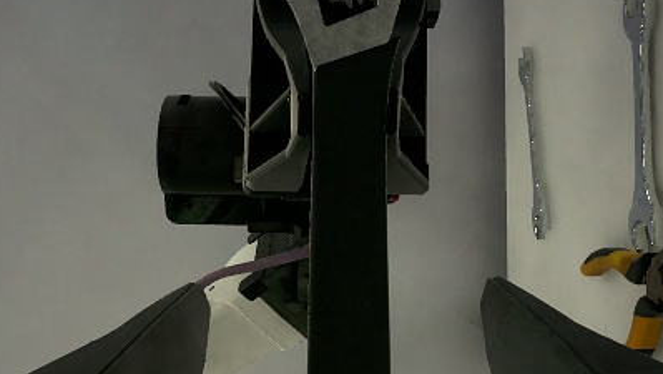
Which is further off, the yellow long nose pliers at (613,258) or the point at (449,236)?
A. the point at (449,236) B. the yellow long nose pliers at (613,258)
A.
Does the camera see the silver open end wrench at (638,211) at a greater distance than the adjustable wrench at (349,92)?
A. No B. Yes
B.
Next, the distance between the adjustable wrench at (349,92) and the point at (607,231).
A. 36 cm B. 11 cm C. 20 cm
A.
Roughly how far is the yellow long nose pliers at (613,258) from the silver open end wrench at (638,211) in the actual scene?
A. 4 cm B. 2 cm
A.
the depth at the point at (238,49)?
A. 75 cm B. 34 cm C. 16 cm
A.
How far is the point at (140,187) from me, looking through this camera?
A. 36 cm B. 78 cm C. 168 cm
B.
